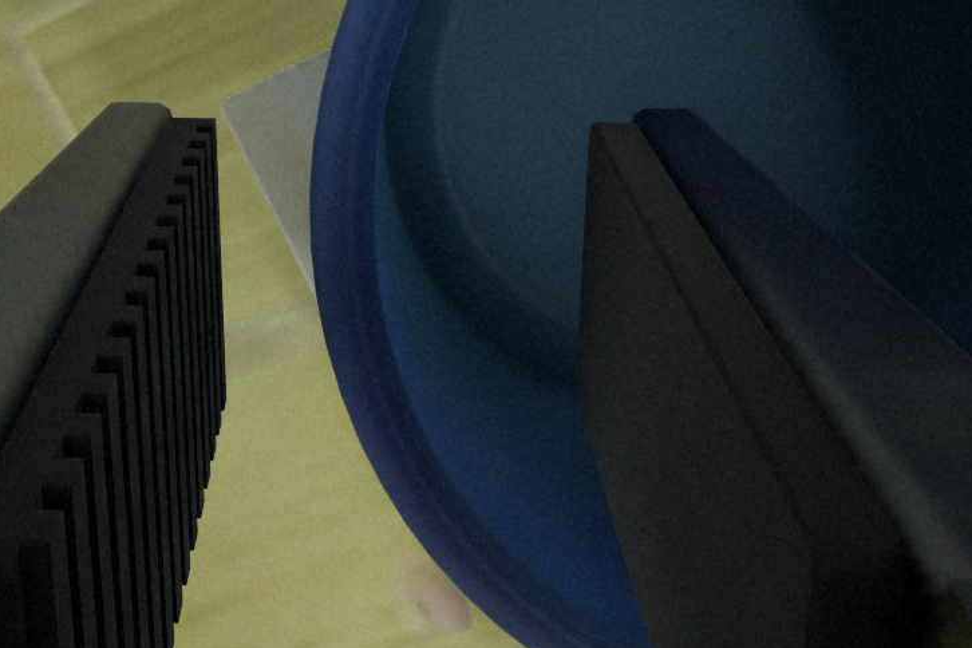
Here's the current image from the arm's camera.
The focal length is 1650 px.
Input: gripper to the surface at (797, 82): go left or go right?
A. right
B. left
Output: A
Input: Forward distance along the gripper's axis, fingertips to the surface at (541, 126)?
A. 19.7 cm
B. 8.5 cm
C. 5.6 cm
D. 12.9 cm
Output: B
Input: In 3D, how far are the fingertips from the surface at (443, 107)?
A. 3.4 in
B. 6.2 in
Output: A
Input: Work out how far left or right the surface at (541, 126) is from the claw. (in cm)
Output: 1.8 cm right.
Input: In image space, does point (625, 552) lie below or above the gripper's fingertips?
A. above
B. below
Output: B
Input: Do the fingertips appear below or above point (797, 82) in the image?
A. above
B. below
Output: B
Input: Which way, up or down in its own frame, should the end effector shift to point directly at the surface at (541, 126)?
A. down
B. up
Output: A
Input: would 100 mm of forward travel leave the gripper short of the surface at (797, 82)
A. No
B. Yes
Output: A
